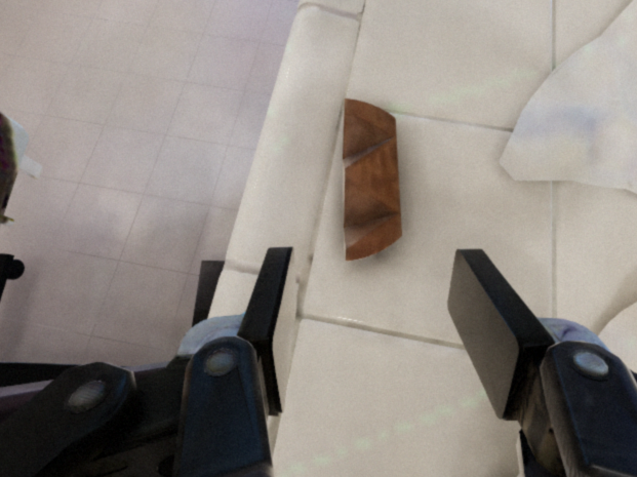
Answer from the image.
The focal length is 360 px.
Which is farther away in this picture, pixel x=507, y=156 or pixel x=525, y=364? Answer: pixel x=507, y=156
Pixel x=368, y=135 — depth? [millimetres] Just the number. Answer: 162
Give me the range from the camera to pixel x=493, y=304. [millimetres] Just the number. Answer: 76
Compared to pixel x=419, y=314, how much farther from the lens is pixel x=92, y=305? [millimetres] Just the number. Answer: 936
